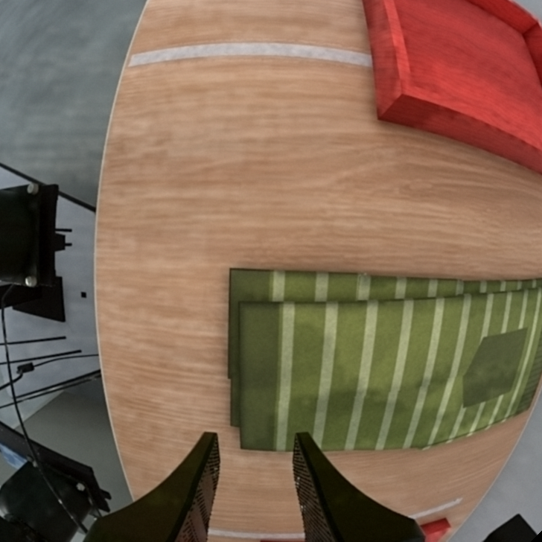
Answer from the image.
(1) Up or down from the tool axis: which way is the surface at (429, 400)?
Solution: down
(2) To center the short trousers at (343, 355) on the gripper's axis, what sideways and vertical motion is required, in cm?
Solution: right 5.4 centimeters / up 1.8 centimeters
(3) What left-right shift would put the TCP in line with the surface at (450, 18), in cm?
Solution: right 18.5 centimeters
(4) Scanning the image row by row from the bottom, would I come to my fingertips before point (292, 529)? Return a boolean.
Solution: false
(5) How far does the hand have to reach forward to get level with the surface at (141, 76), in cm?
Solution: roughly 7.5 centimeters
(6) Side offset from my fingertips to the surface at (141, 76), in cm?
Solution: left 8.6 centimeters
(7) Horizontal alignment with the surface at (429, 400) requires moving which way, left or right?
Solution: right
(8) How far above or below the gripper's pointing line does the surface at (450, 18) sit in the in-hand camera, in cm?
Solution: up 30.7 centimeters
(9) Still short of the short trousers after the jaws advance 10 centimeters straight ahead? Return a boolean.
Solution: false
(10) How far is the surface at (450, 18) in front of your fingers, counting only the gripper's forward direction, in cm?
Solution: roughly 6.4 centimeters
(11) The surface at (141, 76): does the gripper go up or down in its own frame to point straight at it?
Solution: up
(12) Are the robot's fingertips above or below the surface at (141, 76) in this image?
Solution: below
